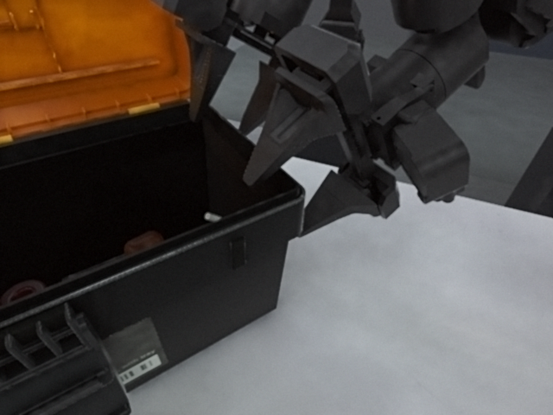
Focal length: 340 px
Is point x=524, y=403 more distant from the camera than 4 inches? Yes or no?
Yes
Point x=286, y=289 is how far from point x=48, y=80? A rough figure will do.
11 inches
Tell me how far into the scene point x=286, y=289 sits, measured from the camera. A rough figure will do.
14 inches
Point x=60, y=371: more than 3.9 inches from the lens or not? Yes or no?
Yes
